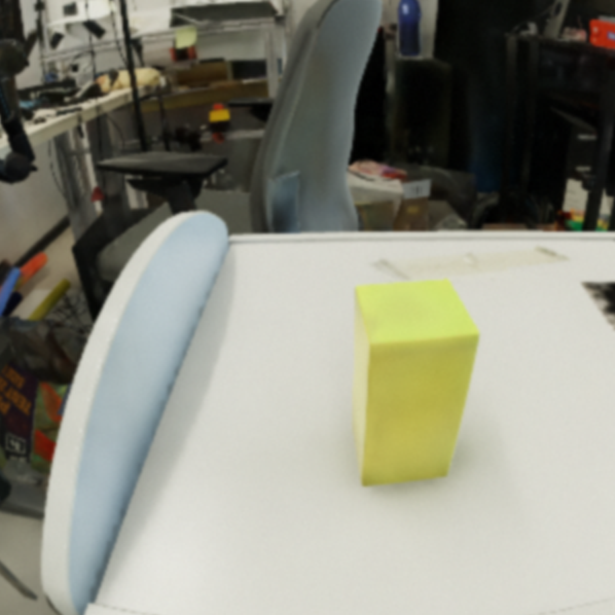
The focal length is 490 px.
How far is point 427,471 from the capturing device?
0.496 feet

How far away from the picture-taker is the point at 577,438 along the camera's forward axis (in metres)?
0.161

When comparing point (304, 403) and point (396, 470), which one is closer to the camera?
point (396, 470)

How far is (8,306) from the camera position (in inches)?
66.57

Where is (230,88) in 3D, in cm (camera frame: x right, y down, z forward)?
(-27.8, -79.9, 164.1)

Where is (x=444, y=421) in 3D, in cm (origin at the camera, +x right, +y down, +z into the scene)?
(4.1, 3.4, 13.8)

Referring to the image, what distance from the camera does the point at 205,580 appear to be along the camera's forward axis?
0.125 meters

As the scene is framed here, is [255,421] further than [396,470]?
Yes

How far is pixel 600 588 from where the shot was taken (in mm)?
110

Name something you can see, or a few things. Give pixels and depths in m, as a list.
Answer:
- yellow block [403,380]: 0.128 m

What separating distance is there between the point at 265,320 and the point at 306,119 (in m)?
0.603

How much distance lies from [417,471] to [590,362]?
4.20 inches

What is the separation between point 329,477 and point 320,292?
12.0 cm

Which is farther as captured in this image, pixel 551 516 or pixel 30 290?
pixel 30 290

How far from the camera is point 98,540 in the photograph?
0.130 metres

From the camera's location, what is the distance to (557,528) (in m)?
0.131

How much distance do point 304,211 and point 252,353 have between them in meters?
0.689

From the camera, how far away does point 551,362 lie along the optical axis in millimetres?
199
